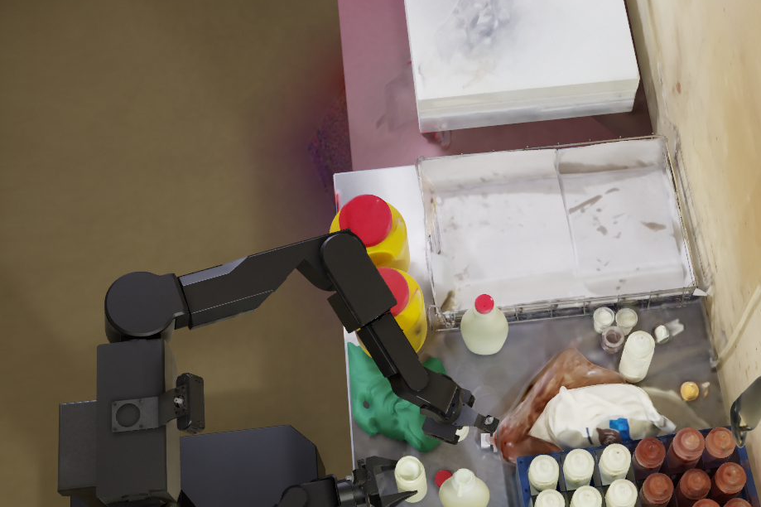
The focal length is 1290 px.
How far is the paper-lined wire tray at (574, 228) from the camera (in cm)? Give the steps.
Physical size ≈ 56.6 cm
Endpoints: (425, 244), (683, 218)
Apparent size = √((683 − 425)² + (244 − 218)²) = 259 px
Depth = focal length × physical size / apparent size = 1290 × 56.6 / 259 = 281.9 cm
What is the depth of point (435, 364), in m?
2.715
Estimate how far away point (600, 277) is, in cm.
278.0
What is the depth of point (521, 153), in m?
2.830
